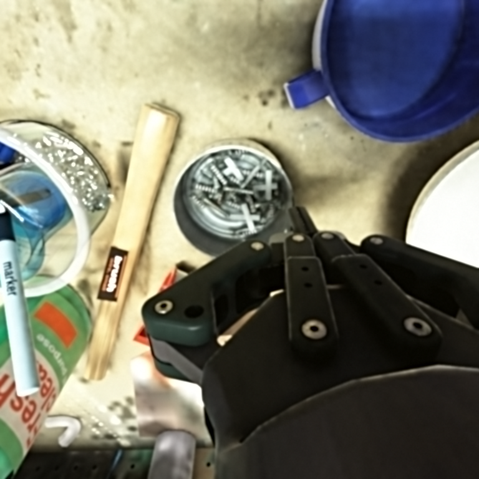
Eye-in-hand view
**Is point [360, 8] left or right of the robot hand?**
right

**left/right distance from the fingertips to the wooden handle near [120, 270]**
left: 13.1 centimeters

**How much do the fingers need to go left or right to get in line with point [429, 234]?**
right: 12.0 centimeters

**Estimate the sideways and vertical offset of point [219, 105] from the gripper's line of sight.**
left: 4.6 centimeters, up: 5.8 centimeters

